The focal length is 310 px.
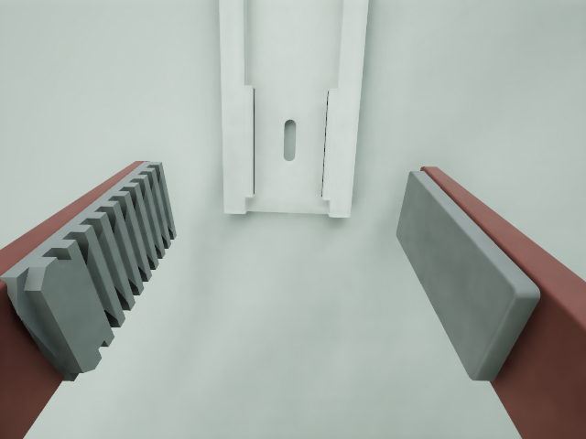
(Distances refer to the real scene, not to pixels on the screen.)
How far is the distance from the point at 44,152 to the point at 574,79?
0.555 feet

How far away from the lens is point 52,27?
0.093m

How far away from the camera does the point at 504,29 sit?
0.092 meters

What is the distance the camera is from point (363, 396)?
12.6 cm

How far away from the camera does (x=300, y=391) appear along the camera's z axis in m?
0.126

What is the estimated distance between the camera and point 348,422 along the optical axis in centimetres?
12.9

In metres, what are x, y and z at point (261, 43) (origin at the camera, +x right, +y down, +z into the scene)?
(-0.009, -0.052, 0.091)

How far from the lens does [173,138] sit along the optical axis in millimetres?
101

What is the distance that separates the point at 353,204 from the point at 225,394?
0.304ft

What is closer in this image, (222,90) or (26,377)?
(26,377)

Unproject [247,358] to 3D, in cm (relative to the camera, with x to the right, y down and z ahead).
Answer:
(-1.8, 5.4, 12.2)

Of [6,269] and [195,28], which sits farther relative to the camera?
[195,28]

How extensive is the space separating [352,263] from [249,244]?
0.038 metres

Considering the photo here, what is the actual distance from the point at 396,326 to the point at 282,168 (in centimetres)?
7.4

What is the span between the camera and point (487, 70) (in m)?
0.095

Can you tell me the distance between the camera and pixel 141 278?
65mm

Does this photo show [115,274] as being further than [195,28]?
No

